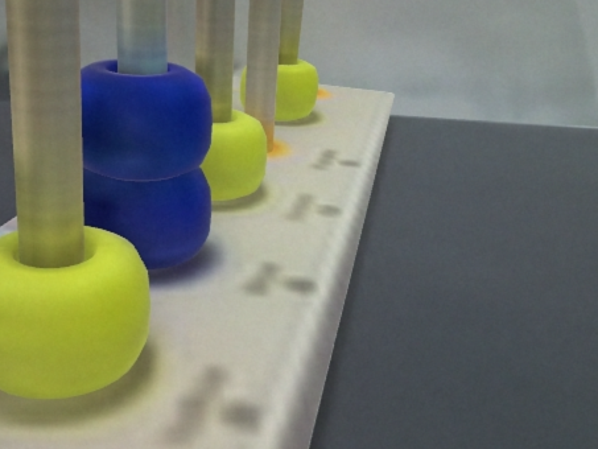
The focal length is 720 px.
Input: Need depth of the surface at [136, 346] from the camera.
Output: 0.105m
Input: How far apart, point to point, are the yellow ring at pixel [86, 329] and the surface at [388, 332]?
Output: 0.073m
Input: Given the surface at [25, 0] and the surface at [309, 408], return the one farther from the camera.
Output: the surface at [309, 408]
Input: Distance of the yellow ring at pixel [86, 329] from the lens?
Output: 0.096m
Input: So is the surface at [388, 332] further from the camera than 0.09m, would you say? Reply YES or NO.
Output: YES
